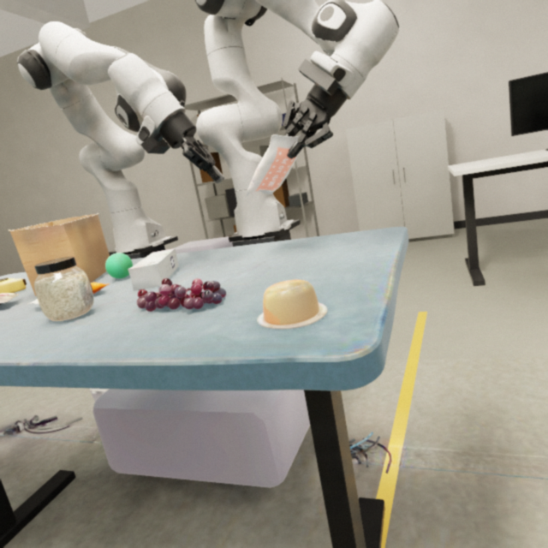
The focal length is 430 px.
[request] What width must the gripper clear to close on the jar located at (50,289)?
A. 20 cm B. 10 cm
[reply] B
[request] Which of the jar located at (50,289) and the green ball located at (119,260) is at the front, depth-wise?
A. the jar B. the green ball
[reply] A
